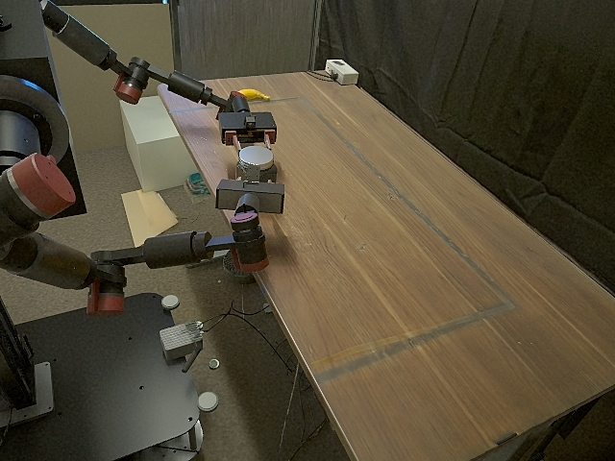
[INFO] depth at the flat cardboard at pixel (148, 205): 249 cm.
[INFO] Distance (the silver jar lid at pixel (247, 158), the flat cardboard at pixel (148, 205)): 156 cm.
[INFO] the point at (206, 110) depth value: 154 cm.
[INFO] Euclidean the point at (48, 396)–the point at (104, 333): 25 cm.
